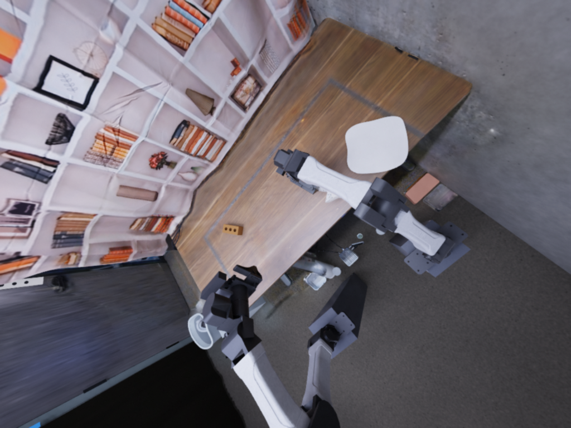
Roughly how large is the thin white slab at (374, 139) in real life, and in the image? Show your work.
Real span ≈ 22.1 cm
Opposite edges: (371, 120), (381, 172)
Apparent span = √((381 − 371)² + (172 − 120)²) = 53 px
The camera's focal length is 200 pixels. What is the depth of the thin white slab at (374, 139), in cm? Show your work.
Depth = focal length × real span ÷ apparent span = 200 × 22.1 ÷ 53 = 83.4 cm
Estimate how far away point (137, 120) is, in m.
0.717
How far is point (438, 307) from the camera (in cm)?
133.5
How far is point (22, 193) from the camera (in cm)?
64.6
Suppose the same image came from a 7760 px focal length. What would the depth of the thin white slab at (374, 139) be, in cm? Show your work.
Depth = focal length × real span ÷ apparent span = 7760 × 22.1 ÷ 53 = 3235.8 cm
